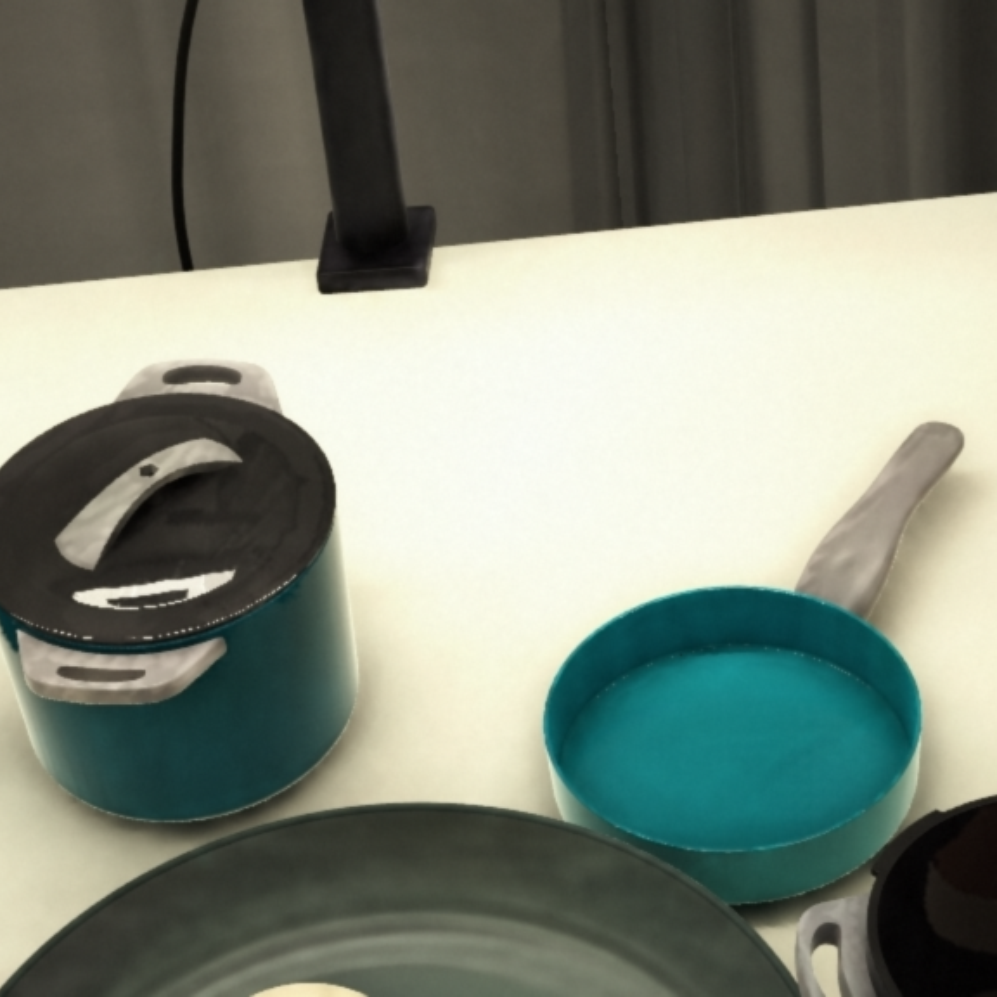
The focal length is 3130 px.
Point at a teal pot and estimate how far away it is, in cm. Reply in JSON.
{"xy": [237, 677], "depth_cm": 92.6}
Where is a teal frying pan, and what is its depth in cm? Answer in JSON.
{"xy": [809, 731], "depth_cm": 96.5}
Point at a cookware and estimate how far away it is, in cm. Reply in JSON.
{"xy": [243, 521], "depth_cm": 93.5}
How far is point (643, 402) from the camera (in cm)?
109.5
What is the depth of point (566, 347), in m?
1.123
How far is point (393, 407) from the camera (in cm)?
110.7
